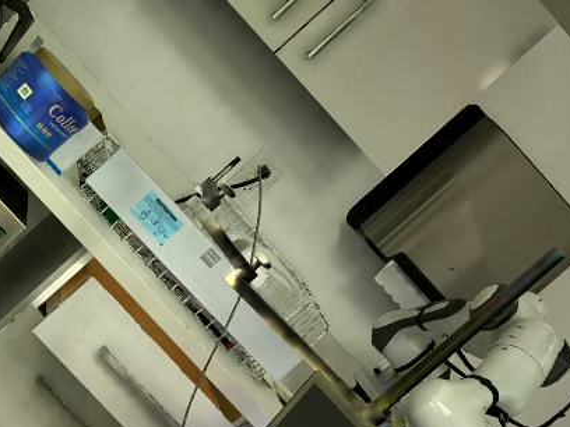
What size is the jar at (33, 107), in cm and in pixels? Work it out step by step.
Actual span ≈ 17.5 cm
Opposite edges: (2, 73), (65, 142)
Span in the image = √((65 - 2)² + (142 - 73)²) = 93 px
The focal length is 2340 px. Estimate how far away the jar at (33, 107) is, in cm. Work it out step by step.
Distance = focal length · actual span / span in the image = 2340 · 17.5 / 93 = 440.3 cm
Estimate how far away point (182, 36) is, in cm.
497.5
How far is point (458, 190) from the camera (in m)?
4.85
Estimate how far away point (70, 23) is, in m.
4.96
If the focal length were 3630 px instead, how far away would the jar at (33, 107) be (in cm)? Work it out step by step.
Distance = focal length · actual span / span in the image = 3630 · 17.5 / 93 = 683.1 cm
